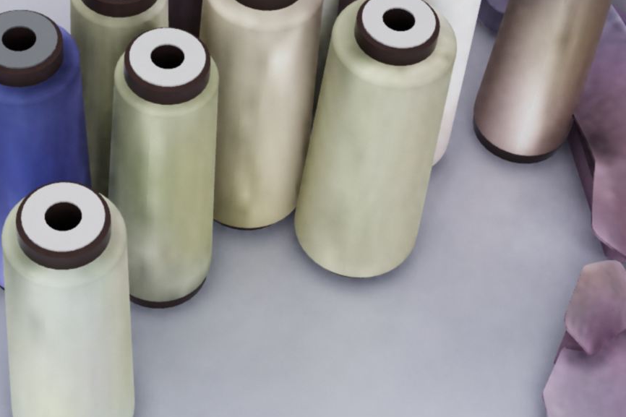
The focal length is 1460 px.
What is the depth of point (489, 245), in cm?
56.7
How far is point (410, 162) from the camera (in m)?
0.50
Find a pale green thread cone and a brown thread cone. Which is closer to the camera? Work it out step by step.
Pale green thread cone: at (53, 279), depth: about 41.1 cm
Brown thread cone: at (533, 69), depth: about 54.7 cm
Compare the depths: 41.1 < 54.7
Closer to the camera: pale green thread cone
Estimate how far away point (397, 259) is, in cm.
54.5
